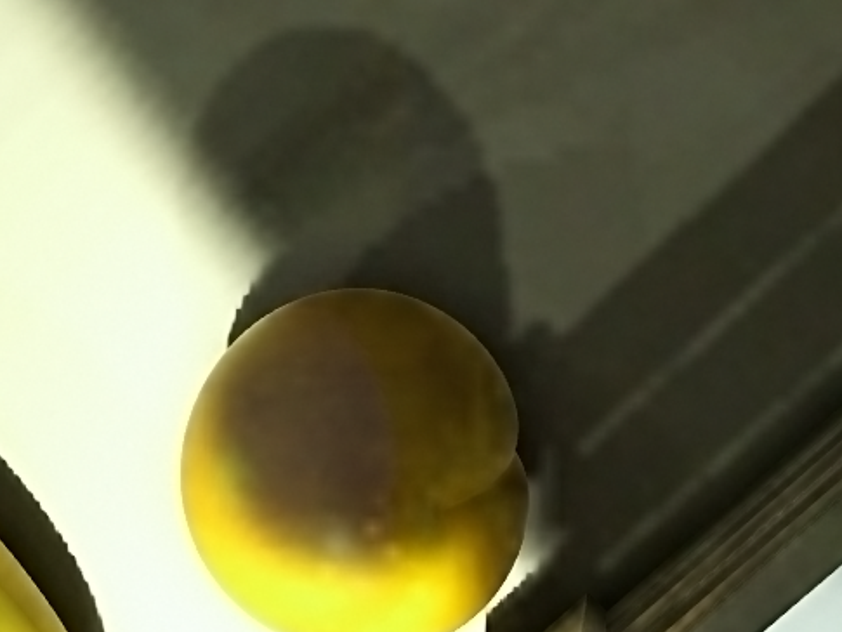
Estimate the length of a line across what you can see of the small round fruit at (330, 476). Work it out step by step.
Actual size ≈ 5.5 cm
Opposite edges: (182, 499), (515, 448)
Size in the image = √((515 - 182)² + (499 - 448)²) = 337 px
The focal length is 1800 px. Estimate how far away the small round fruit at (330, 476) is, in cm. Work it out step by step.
Distance = focal length × actual size / size in the image = 1800 × 5.5 / 337 = 29.4 cm
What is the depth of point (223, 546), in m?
0.288
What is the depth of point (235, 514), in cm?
28.4
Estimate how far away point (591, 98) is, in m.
0.315
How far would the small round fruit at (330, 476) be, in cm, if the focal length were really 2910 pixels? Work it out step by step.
Distance = focal length × actual size / size in the image = 2910 × 5.5 / 337 = 47.5 cm
